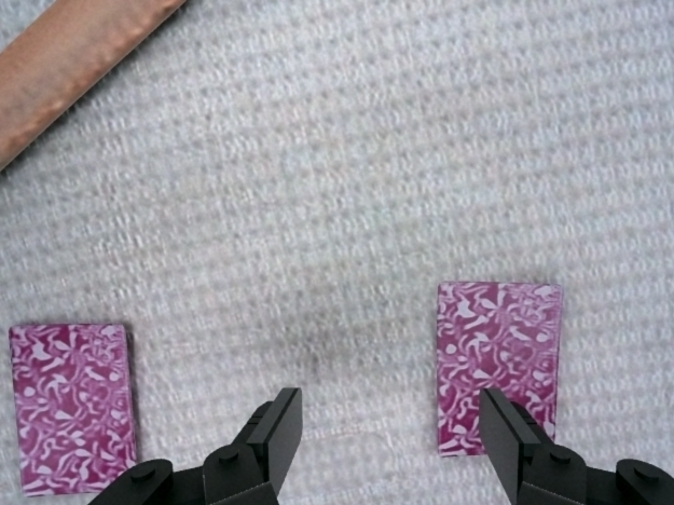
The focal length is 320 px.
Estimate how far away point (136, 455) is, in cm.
16.1
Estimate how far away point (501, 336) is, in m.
0.16
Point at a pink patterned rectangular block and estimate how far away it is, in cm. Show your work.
Pixel: (62, 424)
Edge pixels: (68, 323), (80, 492)
Span in pixels = √((80 − 68)² + (492 − 323)²) = 169 px
True span ≈ 8.7 cm
Depth = focal length × true span ÷ span in pixels = 320 × 8.7 ÷ 169 = 16.5 cm
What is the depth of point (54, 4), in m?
0.13
